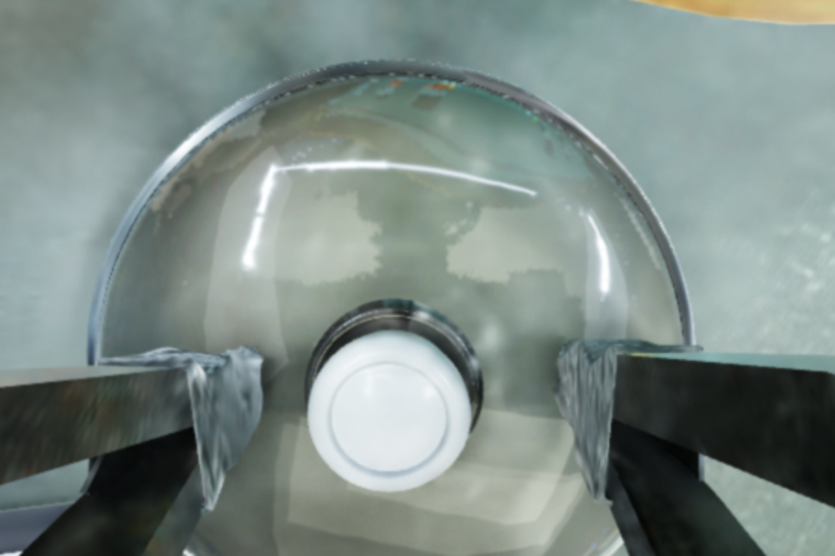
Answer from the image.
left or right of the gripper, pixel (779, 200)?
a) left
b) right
b
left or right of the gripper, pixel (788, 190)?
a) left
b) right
b
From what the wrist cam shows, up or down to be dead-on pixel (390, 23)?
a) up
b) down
a
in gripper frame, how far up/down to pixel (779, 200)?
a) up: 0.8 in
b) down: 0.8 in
a
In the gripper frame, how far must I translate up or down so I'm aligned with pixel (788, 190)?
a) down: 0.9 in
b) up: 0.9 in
b
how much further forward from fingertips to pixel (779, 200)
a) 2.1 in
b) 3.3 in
a
